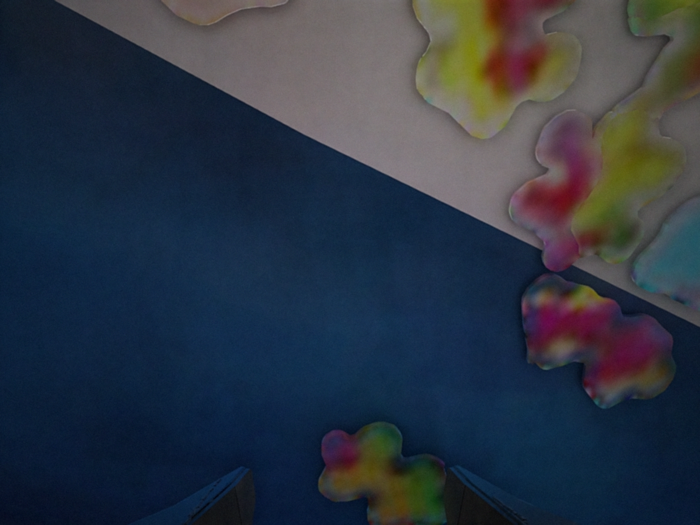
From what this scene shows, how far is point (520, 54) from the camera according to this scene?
10.0cm

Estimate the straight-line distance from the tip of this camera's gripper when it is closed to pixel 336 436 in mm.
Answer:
8

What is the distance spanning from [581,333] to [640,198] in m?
0.032

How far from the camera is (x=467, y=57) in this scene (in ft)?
0.328

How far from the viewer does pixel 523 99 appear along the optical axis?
0.336 ft

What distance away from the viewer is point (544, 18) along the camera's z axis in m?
0.097

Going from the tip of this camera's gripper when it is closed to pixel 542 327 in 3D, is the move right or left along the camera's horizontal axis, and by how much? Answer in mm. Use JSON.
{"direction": "right", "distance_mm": 43}

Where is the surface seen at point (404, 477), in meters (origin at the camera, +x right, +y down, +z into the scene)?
(0.014, 0.055, 0.138)

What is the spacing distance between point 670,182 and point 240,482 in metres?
0.107

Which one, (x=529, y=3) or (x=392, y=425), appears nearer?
(x=529, y=3)

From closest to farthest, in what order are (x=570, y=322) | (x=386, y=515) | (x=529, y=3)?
(x=529, y=3), (x=570, y=322), (x=386, y=515)

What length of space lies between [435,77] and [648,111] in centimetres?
4.1

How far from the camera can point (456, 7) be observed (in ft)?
0.318

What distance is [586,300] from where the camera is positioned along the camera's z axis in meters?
0.118

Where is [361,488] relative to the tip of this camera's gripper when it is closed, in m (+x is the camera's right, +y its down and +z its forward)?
(0.003, 0.012, 0.012)

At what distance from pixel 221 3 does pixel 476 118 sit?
5.1 cm

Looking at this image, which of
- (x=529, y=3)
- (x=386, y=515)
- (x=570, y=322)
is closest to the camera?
(x=529, y=3)

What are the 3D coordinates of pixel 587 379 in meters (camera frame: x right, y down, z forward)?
(0.055, 0.027, 0.126)

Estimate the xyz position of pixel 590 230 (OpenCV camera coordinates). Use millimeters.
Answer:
(50, -7, 112)

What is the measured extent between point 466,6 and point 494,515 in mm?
89

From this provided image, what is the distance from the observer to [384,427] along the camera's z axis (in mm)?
132

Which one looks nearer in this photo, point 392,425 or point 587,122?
point 587,122

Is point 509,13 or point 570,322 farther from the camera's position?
point 570,322

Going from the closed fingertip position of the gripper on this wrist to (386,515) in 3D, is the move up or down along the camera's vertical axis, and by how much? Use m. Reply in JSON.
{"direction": "down", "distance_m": 0.020}

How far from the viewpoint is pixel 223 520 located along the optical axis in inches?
3.98

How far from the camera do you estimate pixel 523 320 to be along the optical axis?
4.76 inches

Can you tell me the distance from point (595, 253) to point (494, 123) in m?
0.036
